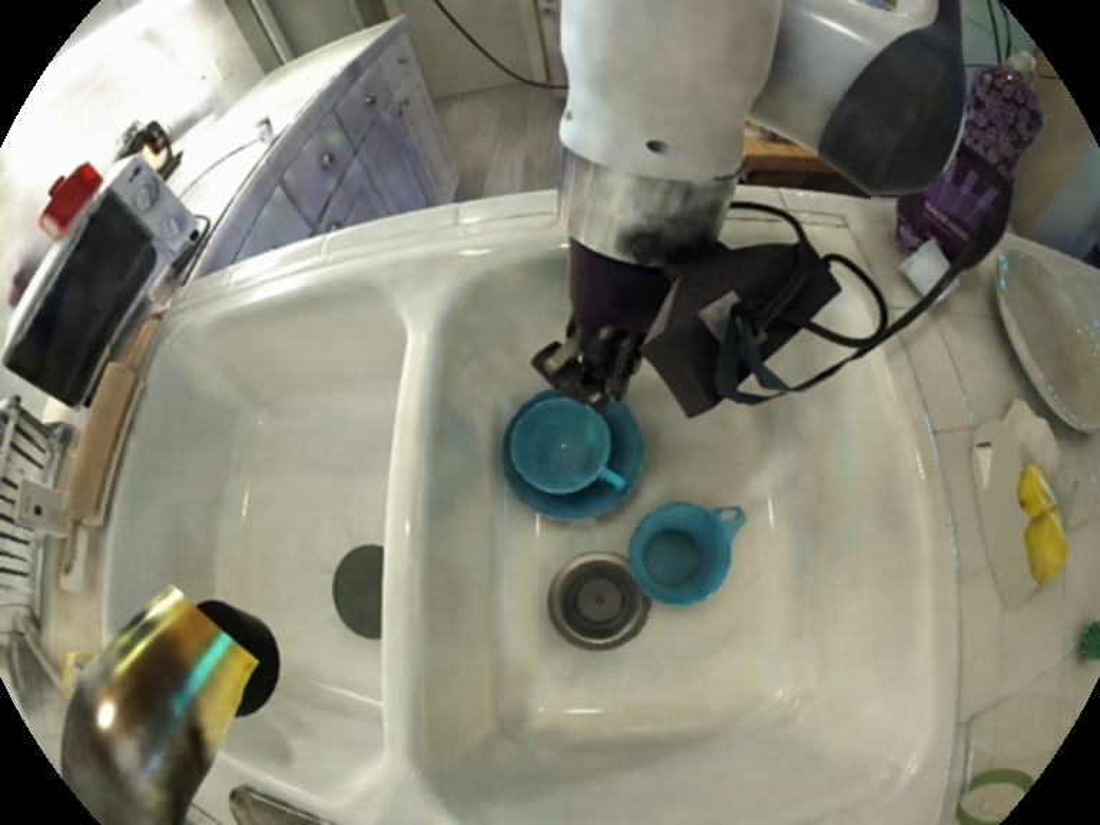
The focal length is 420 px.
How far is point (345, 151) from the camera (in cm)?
80.1
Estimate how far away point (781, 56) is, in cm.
11.9
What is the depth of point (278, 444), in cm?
52.2
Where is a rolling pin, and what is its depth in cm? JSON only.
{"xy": [102, 426], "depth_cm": 28.8}
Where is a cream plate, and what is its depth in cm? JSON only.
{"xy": [1007, 294], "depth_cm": 24.0}
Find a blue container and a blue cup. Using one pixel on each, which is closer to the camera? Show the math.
Blue container: pixel (560, 436), depth ≈ 46.4 cm
Blue cup: pixel (669, 563), depth ≈ 40.1 cm
Depths: 40.1 < 46.4
Answer: blue cup
